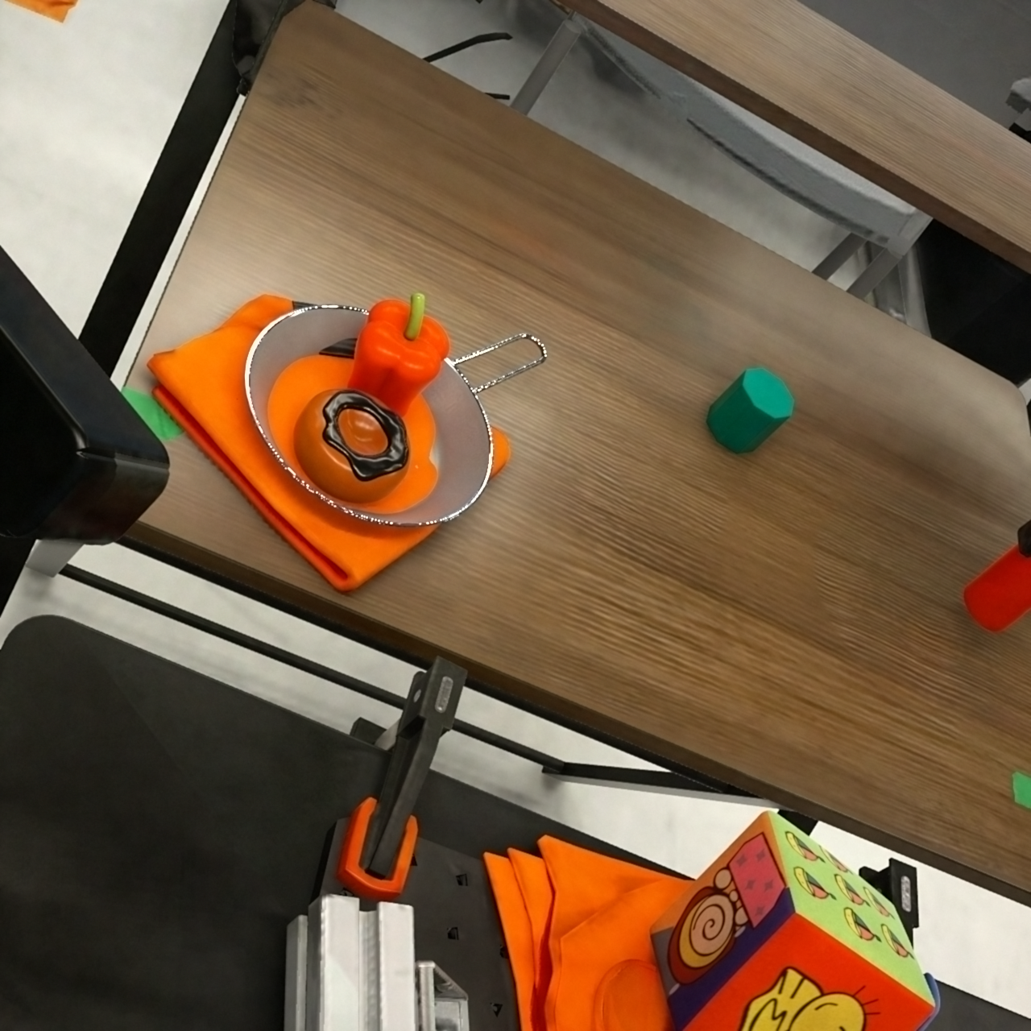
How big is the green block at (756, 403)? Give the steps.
Real size ≈ 5.5 cm
Edge pixels: (719, 442), (780, 380)
Size in pixels = √((780 − 719)² + (442 − 380)²) = 87 px
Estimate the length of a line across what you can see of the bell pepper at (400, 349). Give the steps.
Real size ≈ 4.4 cm
Edge pixels: (362, 328), (439, 371)
Size in pixels = √((439 − 362)² + (371 − 328)²) = 88 px
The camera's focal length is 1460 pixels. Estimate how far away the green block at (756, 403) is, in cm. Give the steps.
Distance = focal length × real size / size in pixels = 1460 × 5.5 / 87 = 92.3 cm
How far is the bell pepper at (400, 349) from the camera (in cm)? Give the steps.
Distance = focal length × real size / size in pixels = 1460 × 4.4 / 88 = 73.0 cm
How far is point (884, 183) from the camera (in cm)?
95.6
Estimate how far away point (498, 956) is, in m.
0.63
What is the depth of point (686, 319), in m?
0.98
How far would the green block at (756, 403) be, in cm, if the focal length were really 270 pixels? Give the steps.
Distance = focal length × real size / size in pixels = 270 × 5.5 / 87 = 17.1 cm
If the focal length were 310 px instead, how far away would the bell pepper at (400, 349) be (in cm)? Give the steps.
Distance = focal length × real size / size in pixels = 310 × 4.4 / 88 = 15.5 cm
